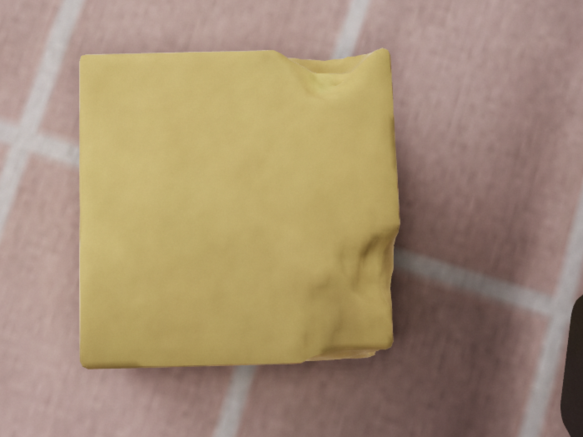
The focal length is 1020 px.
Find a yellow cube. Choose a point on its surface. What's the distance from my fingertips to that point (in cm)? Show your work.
Where the fingertips would meet: at (249, 353), depth ≈ 9.0 cm
Yellow cube: at (263, 260), depth ≈ 10.5 cm
Forward = object depth − fingertip depth = 10.5 − 9.0 = 1.5 cm
Right of the fingertips ≈ 0.2 cm
Down from the fingertips ≈ -0.6 cm
Total distance = √(forward² + right² + down²) = √(1.5² + 0.2² + (-0.6)²) = 1.6 cm
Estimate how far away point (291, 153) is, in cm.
10.7
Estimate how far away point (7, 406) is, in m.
0.137
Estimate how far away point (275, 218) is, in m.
0.106
